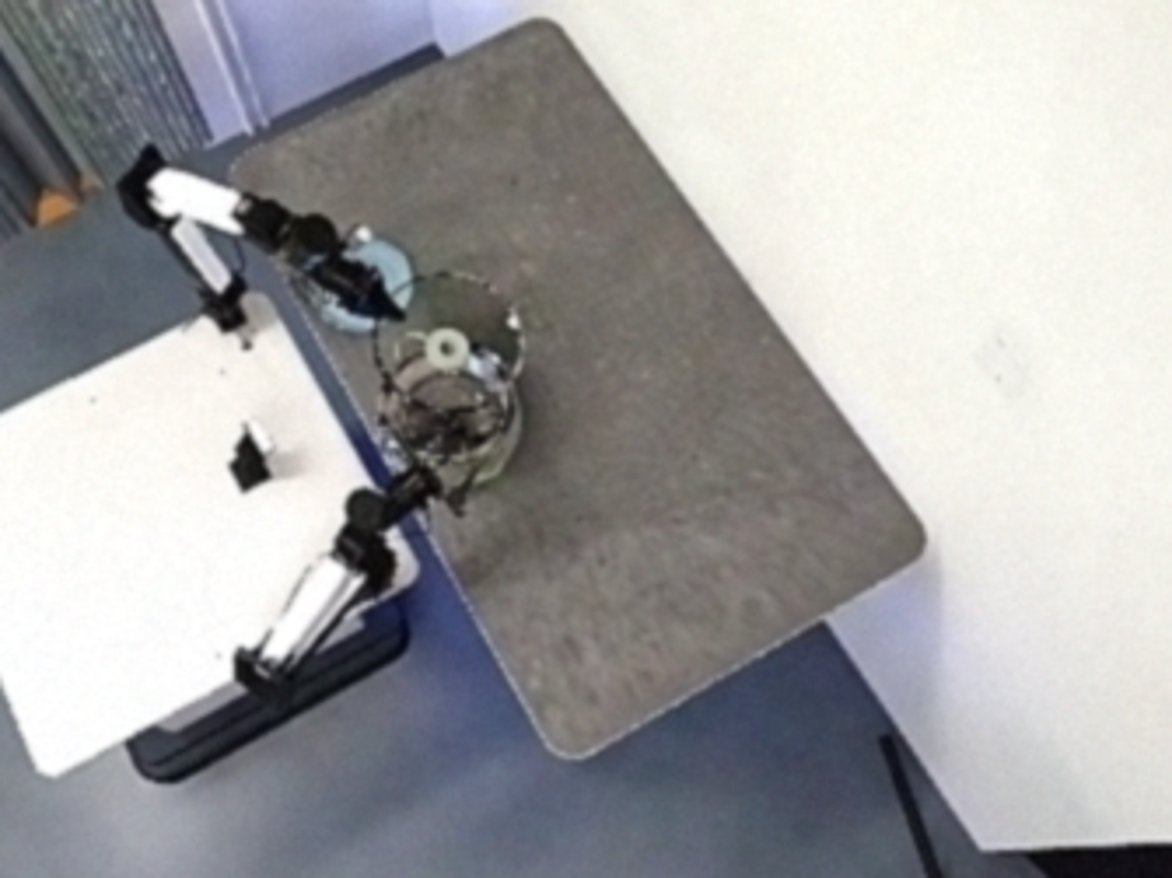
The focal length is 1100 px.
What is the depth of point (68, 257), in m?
3.040
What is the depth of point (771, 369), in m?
2.051
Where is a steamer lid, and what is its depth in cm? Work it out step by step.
Position in the image: (460, 330)
Edges: (370, 344), (523, 344)
Size in pixels = 523 - 370 = 153 px
Physical size: about 23.9 cm
Depth = focal length * physical size / size in pixels = 1100 * 23.9 / 153 = 171.8 cm
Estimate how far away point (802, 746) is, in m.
2.557
